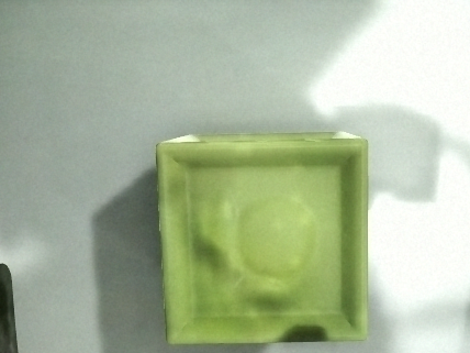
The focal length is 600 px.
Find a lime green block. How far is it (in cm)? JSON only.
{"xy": [304, 252], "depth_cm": 15.8}
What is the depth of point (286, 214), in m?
0.16
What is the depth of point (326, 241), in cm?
15.9
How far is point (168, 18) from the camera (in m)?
0.20
